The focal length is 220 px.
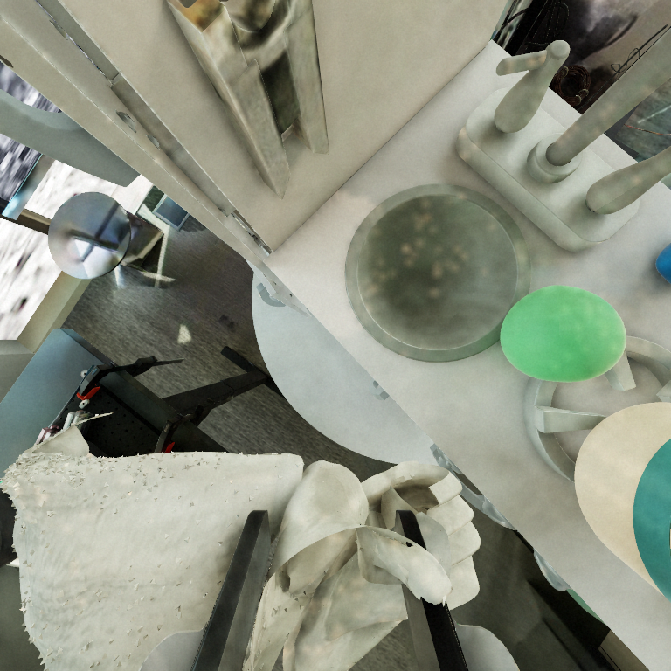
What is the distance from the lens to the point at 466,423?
0.638ft

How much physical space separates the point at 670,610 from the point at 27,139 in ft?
1.67

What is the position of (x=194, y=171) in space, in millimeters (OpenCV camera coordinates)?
(-125, -145, 192)

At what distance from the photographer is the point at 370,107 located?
0.16 m

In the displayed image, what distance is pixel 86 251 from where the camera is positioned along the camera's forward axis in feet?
3.84

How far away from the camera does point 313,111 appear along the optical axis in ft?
0.36

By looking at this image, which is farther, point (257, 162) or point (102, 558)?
point (257, 162)

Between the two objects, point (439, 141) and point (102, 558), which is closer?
point (102, 558)

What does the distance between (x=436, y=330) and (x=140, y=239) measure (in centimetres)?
189.6

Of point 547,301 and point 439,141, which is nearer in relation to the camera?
point 547,301

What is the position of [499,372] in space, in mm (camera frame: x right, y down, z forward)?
(146, 33, 194)

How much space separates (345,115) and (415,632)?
0.833 ft

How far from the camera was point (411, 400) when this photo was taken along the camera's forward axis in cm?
19.8

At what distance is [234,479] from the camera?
9.2cm

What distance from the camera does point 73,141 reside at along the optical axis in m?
0.10

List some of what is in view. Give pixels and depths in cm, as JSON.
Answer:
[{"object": "sink basin", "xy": [411, 299], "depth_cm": 26.3}]

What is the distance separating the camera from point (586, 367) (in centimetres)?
13.6

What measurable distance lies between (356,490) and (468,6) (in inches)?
12.75
